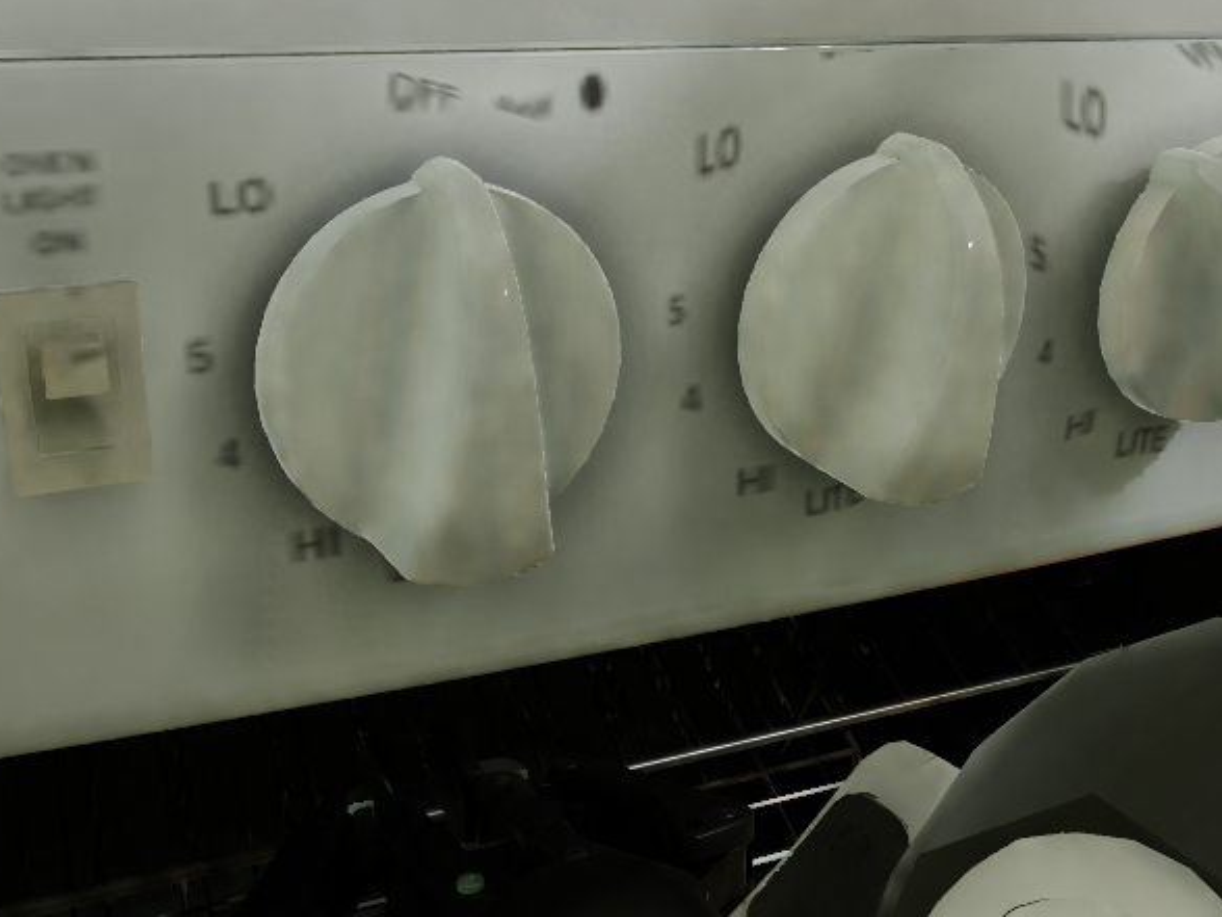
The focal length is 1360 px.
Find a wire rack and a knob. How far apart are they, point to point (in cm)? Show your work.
Wire rack: pixel (784, 797), depth: about 51.0 cm
Knob: pixel (449, 319), depth: about 16.5 cm
Difference across the image: about 18.1 cm
Depth difference = 51.0 - 16.5 = 34.5 cm
Total distance = sqrt(difference across the image^2 + depth difference^2) = sqrt(18.1^2 + 34.5^2) = 39.0 cm
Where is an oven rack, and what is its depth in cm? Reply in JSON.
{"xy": [772, 737], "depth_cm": 46.1}
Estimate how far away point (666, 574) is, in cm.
22.2
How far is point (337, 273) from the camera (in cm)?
17.0
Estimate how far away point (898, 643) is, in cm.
63.4
